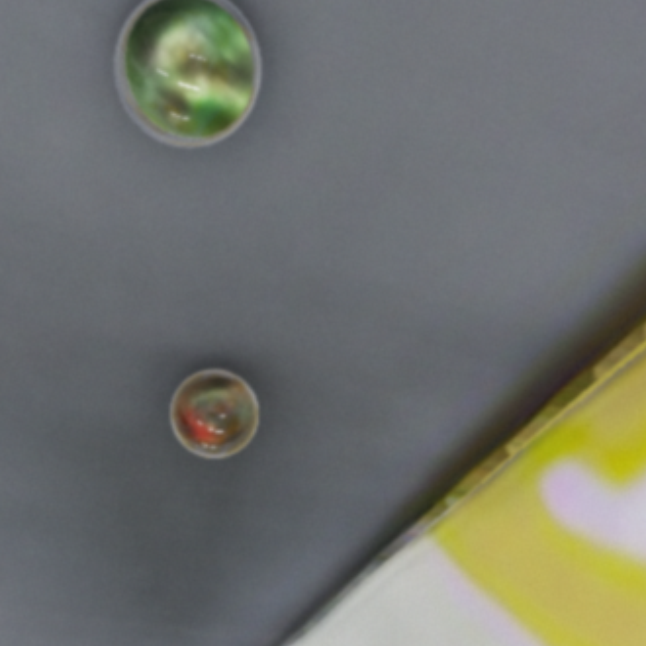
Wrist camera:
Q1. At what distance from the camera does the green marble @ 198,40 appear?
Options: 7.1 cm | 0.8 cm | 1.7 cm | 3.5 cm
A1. 7.1 cm

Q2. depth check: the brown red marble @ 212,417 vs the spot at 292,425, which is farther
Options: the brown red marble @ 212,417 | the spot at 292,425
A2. the spot at 292,425

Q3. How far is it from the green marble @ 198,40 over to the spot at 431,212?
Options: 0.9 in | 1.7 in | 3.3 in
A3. 1.7 in

